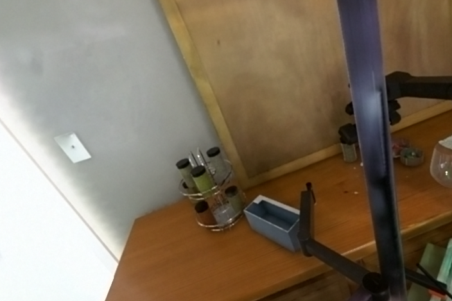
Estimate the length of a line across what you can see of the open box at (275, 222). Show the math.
Actual size ~ 10.9 cm
Opposite edges: (267, 237), (285, 204)
Size in the image = sqrt((285 - 267)**2 + (237 - 204)**2) = 38 px
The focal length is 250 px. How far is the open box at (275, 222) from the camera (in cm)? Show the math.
Depth = focal length * actual size / size in the image = 250 * 10.9 / 38 = 71.7 cm
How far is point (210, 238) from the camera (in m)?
0.790
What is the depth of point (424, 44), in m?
0.858
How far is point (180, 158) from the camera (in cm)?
99.5
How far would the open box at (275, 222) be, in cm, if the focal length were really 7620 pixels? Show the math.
Depth = focal length * actual size / size in the image = 7620 * 10.9 / 38 = 2185.7 cm
